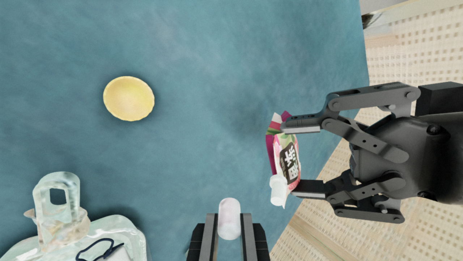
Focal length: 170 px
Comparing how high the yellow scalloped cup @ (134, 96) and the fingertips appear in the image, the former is higher.
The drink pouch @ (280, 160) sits 96 mm from the gripper's fingertips.
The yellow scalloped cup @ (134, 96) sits 177 mm from the gripper's fingertips.
